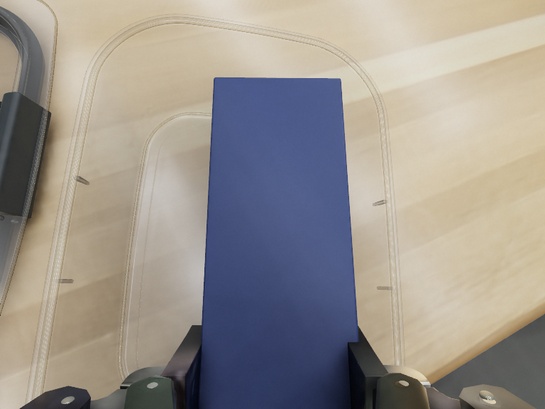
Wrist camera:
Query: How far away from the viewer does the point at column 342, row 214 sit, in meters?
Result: 0.124
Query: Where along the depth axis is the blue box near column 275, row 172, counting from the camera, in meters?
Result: 0.128
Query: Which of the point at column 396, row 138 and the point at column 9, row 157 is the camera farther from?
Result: point at column 396, row 138
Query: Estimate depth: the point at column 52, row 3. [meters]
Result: 0.197
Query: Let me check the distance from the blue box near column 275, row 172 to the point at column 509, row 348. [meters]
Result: 1.553
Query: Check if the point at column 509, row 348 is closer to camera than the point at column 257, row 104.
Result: No.
